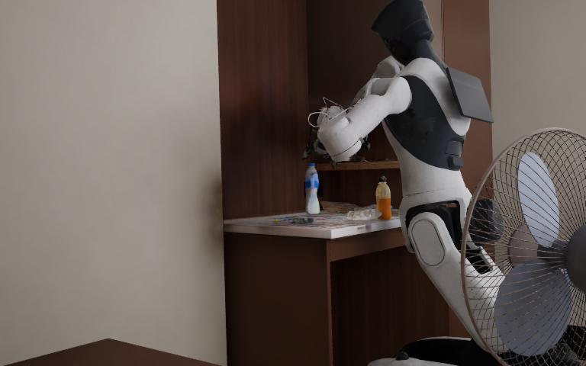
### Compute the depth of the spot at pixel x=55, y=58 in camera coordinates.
1.82 m

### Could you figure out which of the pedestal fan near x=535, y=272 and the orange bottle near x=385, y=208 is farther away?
the orange bottle

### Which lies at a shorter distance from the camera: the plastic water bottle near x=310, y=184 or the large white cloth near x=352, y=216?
the large white cloth

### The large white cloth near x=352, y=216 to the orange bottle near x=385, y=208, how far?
0.13 m

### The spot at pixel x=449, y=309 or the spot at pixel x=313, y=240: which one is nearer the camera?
the spot at pixel x=313, y=240

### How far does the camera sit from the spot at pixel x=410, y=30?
2.16 m

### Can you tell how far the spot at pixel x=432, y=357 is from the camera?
2.34 m

